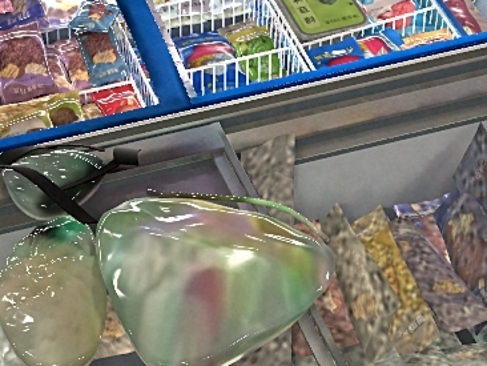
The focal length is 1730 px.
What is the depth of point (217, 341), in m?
2.156
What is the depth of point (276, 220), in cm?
234.7
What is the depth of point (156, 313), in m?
2.176
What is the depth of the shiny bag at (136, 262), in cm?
228.2
